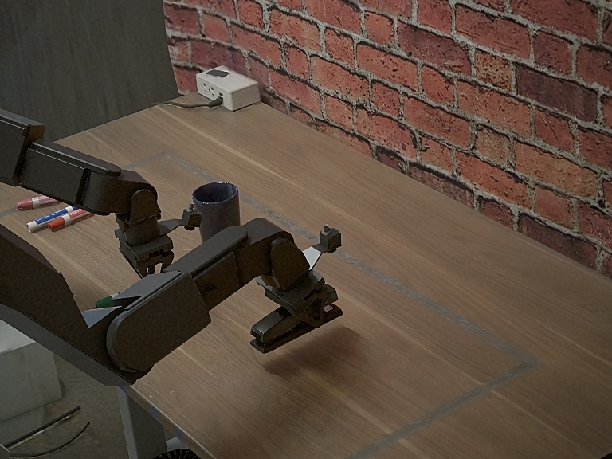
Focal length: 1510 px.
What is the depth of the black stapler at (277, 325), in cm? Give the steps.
Physical size ≈ 5.3 cm
Endpoints: (271, 312), (287, 343)
Size in pixels = sqrt((287 - 271)^2 + (343 - 312)^2) = 35 px
Distance from the camera = focal length * physical size / size in pixels = 1510 * 5.3 / 35 = 228.7 cm
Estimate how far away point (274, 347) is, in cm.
229.9
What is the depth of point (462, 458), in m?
2.078
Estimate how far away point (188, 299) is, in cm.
206.4
